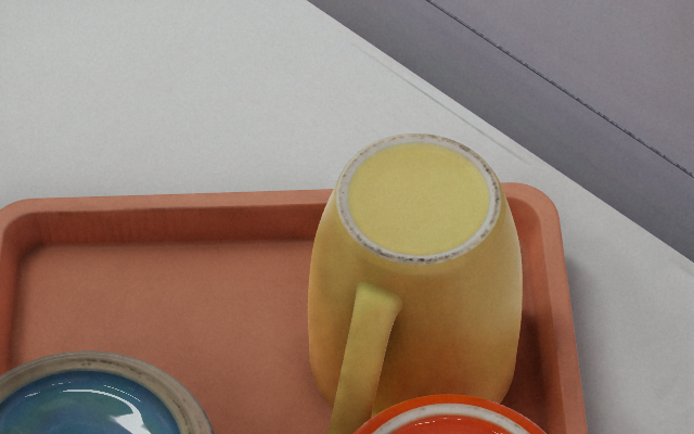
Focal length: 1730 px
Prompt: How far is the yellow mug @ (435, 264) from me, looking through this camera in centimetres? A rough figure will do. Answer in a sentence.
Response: The distance between the lens and the yellow mug @ (435, 264) is 58 centimeters.

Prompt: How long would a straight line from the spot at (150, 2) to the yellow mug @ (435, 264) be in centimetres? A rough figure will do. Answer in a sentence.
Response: Measured point to point, the spot at (150, 2) and the yellow mug @ (435, 264) are 29 centimeters apart.

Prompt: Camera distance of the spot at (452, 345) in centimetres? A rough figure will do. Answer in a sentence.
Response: The estimated depth of the spot at (452, 345) from the camera is 60 centimeters.

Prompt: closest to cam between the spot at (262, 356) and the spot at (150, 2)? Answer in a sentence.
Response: Looking at the spot at (262, 356) and the spot at (150, 2), what sits nearer the lens is the spot at (262, 356).

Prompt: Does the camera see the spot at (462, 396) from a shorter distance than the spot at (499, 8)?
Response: yes

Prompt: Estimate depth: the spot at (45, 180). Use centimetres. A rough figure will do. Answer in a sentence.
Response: The spot at (45, 180) is at a depth of 75 centimeters.

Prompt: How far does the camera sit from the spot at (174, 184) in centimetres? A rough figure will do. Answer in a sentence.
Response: The spot at (174, 184) has a depth from the camera of 75 centimeters.

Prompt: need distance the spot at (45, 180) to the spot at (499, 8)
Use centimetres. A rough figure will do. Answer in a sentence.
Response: The distance separating the spot at (45, 180) and the spot at (499, 8) is roughly 22 centimeters.

